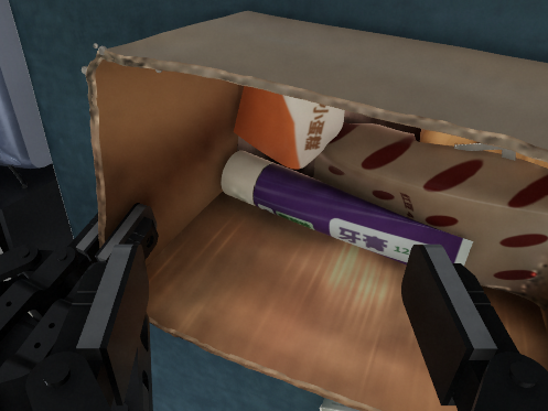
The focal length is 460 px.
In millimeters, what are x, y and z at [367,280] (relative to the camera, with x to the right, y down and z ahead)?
(55, 45, 274)

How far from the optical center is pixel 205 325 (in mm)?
234

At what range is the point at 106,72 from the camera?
0.179 m

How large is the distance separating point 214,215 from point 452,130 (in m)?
0.200

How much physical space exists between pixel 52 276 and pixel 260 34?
152 millimetres

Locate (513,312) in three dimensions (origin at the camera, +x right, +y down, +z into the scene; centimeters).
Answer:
(13.5, 6.1, 26.7)

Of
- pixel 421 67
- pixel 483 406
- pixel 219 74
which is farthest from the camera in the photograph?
pixel 421 67

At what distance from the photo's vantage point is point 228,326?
235 millimetres

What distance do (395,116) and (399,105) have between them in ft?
0.034

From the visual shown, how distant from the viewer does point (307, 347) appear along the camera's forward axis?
229mm

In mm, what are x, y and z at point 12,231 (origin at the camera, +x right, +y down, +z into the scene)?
(-312, 32, 528)

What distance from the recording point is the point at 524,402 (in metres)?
0.089

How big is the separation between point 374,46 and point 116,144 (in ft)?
0.455

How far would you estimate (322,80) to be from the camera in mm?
164

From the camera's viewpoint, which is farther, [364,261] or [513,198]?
[364,261]

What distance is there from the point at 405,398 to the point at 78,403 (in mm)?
168

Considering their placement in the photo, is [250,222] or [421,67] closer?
[421,67]

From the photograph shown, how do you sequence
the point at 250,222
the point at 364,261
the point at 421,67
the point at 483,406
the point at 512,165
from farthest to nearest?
1. the point at 250,222
2. the point at 364,261
3. the point at 512,165
4. the point at 421,67
5. the point at 483,406

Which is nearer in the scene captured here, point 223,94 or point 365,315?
point 365,315

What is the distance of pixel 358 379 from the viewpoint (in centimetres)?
21.7

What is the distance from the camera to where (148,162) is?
228mm

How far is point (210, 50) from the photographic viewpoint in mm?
183

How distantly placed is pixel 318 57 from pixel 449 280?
118mm
